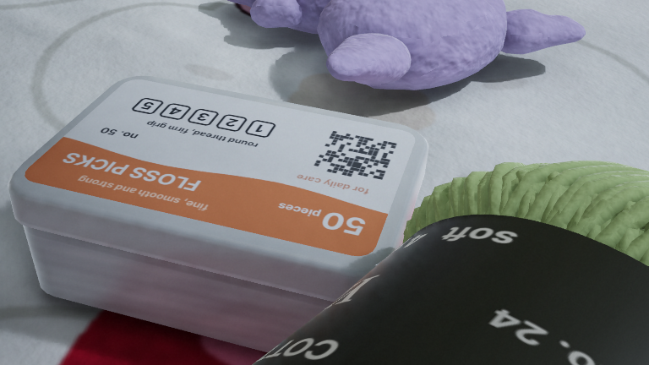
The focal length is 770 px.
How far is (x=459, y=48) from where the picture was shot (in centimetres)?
24.4

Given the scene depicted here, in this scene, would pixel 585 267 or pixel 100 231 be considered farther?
pixel 100 231

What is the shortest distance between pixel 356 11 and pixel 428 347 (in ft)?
0.567

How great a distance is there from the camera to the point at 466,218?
116 mm

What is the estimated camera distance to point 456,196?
125 mm

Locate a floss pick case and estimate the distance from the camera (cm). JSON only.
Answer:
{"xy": [296, 209], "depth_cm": 15.8}

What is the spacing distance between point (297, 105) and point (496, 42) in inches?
3.67

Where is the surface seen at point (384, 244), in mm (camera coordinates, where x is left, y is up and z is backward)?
(-12, -12, -151)

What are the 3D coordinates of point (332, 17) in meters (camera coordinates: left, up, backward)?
(-0.003, 0.054, -0.249)

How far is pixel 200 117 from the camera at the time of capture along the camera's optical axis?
18.6 centimetres

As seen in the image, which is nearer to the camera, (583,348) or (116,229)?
(583,348)

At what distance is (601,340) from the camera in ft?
0.292

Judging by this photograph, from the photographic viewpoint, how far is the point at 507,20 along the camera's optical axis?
0.265m

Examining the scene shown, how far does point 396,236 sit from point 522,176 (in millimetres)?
42

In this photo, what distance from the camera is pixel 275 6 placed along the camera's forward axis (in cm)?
27.4

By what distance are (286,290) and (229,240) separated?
15 mm

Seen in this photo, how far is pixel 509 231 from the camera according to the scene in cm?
10.7

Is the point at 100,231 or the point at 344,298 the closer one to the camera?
the point at 344,298
